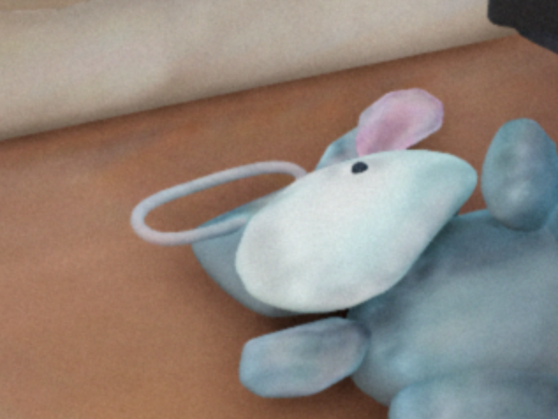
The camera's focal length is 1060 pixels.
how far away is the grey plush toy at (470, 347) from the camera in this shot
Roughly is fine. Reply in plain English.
16 cm or so.
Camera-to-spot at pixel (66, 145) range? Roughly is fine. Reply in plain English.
The spot at pixel (66, 145) sits about 23 cm away.
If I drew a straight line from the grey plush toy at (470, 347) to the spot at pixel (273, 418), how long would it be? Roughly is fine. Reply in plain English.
Estimated: 4 cm.
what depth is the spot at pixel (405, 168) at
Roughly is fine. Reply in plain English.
Roughly 17 cm from the viewpoint.
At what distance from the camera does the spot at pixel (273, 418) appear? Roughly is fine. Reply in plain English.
It's 19 cm away.
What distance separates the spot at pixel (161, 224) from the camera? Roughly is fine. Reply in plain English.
Close to 22 cm.
